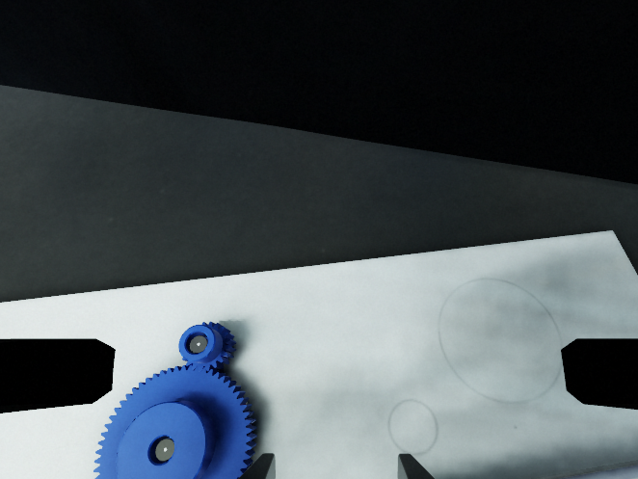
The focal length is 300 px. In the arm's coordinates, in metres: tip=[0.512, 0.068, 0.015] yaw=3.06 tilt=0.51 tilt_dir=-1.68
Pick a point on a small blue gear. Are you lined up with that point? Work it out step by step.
Small blue gear: at (218, 349)
Going straight down, the gripper lands at: (335, 451)
Error right in the picture: about -0.053 m
Error up in the picture: about 0.041 m
Picture right, in the arm's axes = (cos(yaw), sin(yaw)) = (cos(3.06), sin(3.06)) = (-0.997, 0.082)
Picture up, in the arm's axes = (-sin(yaw), cos(yaw)) = (-0.082, -0.997)
Move = error right * picture right + error up * picture up = -0.053 * (-0.997, 0.082) + 0.041 * (-0.082, -0.997) = (0.049, -0.045) m
New position = tip + move = (0.512, 0.068) + (0.049, -0.045) = (0.561, 0.023) m
Distance to move = sqrt(0.049^2 + (-0.045)^2) = 0.067 m
Lined up (within 0.02 m)? 0.067 >= 0.02, so no
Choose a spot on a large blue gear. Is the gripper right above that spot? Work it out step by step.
Large blue gear: at (209, 427)
Going straight down, the gripper lands at: (335, 451)
Error right in the picture: about -0.051 m
Error up in the picture: about 0.011 m
Picture right, in the arm's axes = (cos(yaw), sin(yaw)) = (cos(3.06), sin(3.06)) = (-0.997, 0.082)
Picture up, in the arm's axes = (-sin(yaw), cos(yaw)) = (-0.082, -0.997)
Move = error right * picture right + error up * picture up = -0.051 * (-0.997, 0.082) + 0.011 * (-0.082, -0.997) = (0.050, -0.015) m
New position = tip + move = (0.512, 0.068) + (0.050, -0.015) = (0.562, 0.053) m
Distance to move = sqrt(0.050^2 + (-0.015)^2) = 0.052 m
Lined up (within 0.02 m)? 0.052 >= 0.02, so no
